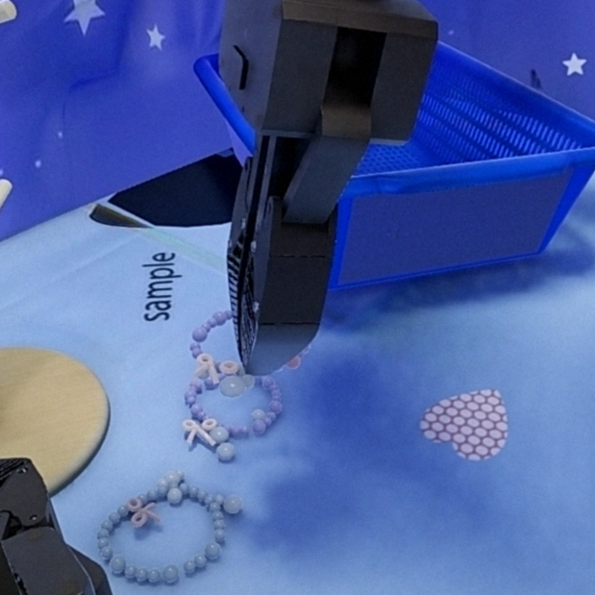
Identify whichever of the spot at pixel column 402, row 61 and the lavender beaded bracelet @ column 231, row 383 lies farther from the camera.
Answer:
lavender beaded bracelet @ column 231, row 383
how much further back is the blue-grey beaded bracelet @ column 169, row 484 compared to the spot at pixel column 47, row 528
(Unit: metres) Round it.
Answer:
0.16
Between the lilac bracelet @ column 219, row 430 and the spot at pixel column 289, row 331, what's closest to the camera?
Answer:
spot at pixel column 289, row 331
Estimate how far from the lens the spot at pixel column 587, row 82 is. (Unit: metres) Round it.
Answer:
0.82
Checking: how far is the spot at pixel column 297, row 359 from my camera right now (metres)? Round it.
Answer:
0.34
I'd like to know which is nearer the camera: the spot at pixel column 84, row 562 or the spot at pixel column 246, row 271.
Answer:
spot at pixel column 84, row 562
